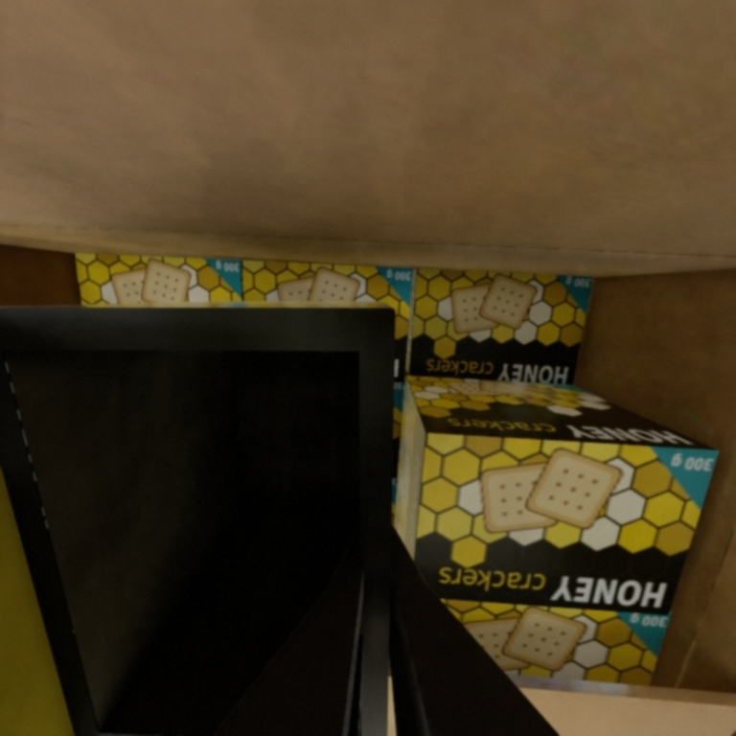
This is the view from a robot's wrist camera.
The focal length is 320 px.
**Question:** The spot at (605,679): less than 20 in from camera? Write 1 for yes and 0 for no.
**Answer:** 1

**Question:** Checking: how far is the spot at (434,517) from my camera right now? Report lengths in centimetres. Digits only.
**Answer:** 16.7

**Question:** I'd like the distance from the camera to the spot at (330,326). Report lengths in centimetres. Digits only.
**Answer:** 7.1

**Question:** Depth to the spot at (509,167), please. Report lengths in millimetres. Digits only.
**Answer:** 70

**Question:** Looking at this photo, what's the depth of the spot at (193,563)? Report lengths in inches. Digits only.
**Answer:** 6.0

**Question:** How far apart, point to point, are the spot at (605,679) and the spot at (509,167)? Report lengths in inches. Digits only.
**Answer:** 10.9

